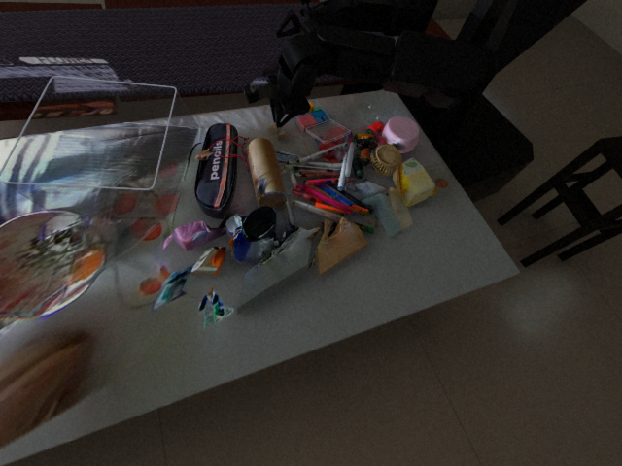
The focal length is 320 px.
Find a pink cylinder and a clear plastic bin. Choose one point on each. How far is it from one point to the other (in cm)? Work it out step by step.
Pink cylinder: pixel (399, 137), depth ≈ 81.7 cm
Clear plastic bin: pixel (120, 142), depth ≈ 74.5 cm
Offset across the image ≈ 68.1 cm
Depth offset = 81.7 - 74.5 = 7.2 cm
Total distance = √(offset across the image² + depth offset²) = √(68.1² + 7.2²) = 68.5 cm
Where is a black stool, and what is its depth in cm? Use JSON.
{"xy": [583, 215], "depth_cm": 101.6}
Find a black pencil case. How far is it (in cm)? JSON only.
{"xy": [209, 181], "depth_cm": 66.5}
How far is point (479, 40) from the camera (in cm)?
97.7
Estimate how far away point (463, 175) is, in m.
1.092
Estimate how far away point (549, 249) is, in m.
1.133
